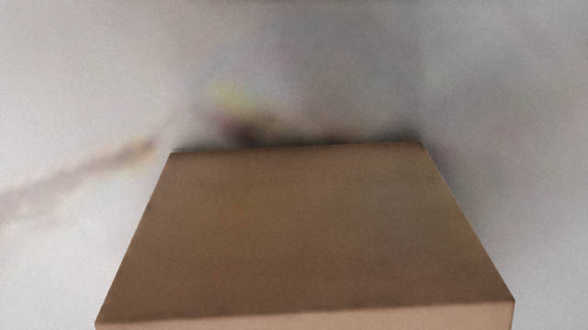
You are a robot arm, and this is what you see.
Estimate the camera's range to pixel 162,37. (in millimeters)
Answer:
It's about 119 millimeters away.
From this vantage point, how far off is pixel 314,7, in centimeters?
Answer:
Maybe 11.7 centimeters.
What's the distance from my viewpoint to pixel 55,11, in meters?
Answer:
0.116 meters.
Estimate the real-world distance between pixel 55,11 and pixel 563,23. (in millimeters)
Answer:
Approximately 109 millimeters.
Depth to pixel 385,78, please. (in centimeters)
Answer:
Around 12.4 centimeters.
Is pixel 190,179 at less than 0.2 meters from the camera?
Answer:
Yes
